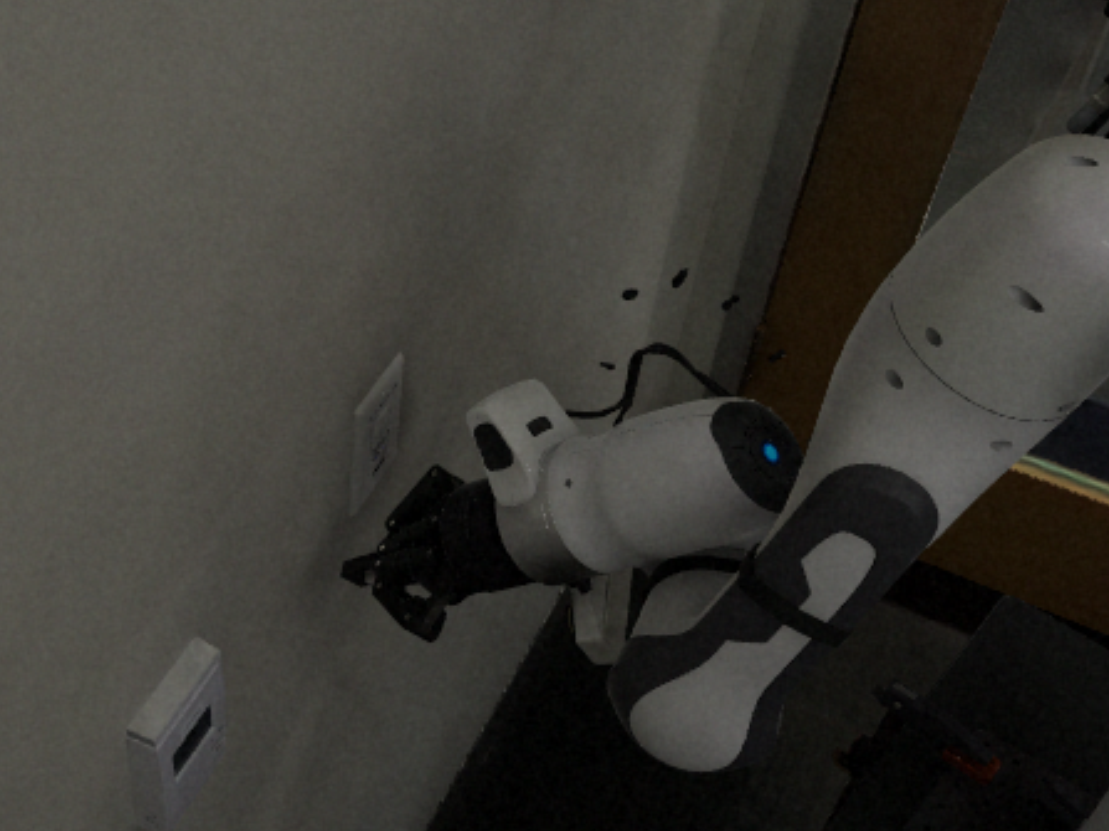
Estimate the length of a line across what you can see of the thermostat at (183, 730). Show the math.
Real size ≈ 10.4 cm
Opposite edges: (134, 802), (223, 672)
Size in pixels = √((223 - 134)² + (802 - 672)²) = 158 px
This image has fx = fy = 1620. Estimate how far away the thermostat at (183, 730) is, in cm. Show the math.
Depth = focal length × real size / size in pixels = 1620 × 10.4 / 158 = 106.6 cm
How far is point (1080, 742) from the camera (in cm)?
132.2
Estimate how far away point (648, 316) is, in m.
2.163
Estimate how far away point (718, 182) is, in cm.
226.3
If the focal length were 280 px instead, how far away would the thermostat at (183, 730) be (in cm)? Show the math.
Depth = focal length × real size / size in pixels = 280 × 10.4 / 158 = 18.4 cm
